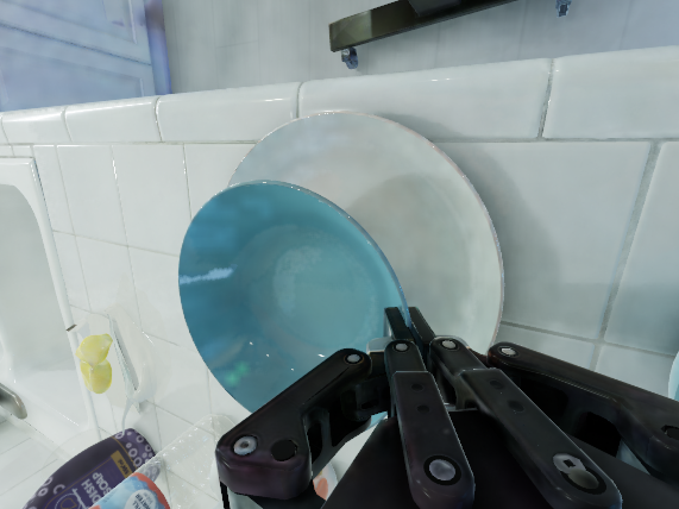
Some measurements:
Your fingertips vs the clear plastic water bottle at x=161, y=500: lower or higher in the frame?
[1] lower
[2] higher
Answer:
[2] higher
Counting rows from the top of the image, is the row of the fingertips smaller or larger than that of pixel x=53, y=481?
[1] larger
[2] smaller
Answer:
[2] smaller
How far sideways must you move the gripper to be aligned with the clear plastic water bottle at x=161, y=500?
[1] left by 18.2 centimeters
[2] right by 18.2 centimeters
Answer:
[1] left by 18.2 centimeters
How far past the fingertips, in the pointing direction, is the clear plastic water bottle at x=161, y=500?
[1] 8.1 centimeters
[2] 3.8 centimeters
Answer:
[1] 8.1 centimeters
